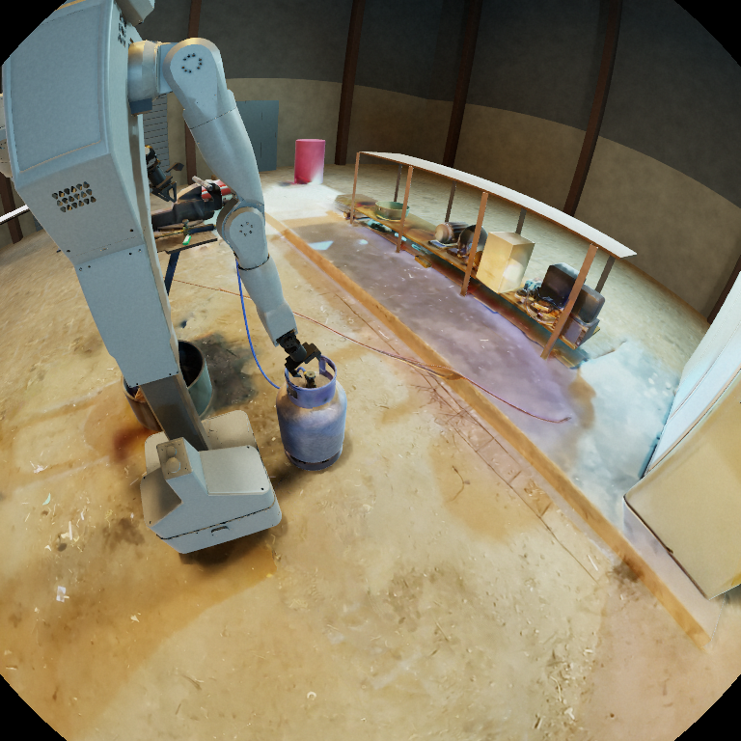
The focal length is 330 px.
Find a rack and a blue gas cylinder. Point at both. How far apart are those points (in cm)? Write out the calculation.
Rack: pixel (551, 310), depth: about 218.0 cm
Blue gas cylinder: pixel (323, 430), depth: about 129.3 cm
Difference across the image: about 168.2 cm
Depth difference = 218.0 - 129.3 = 88.7 cm
Straight-line distance = sqrt(difference across the image^2 + depth difference^2) = sqrt(168.2^2 + 88.7^2) = 190.2 cm
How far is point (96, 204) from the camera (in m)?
0.373
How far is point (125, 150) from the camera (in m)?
0.371
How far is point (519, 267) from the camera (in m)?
2.352
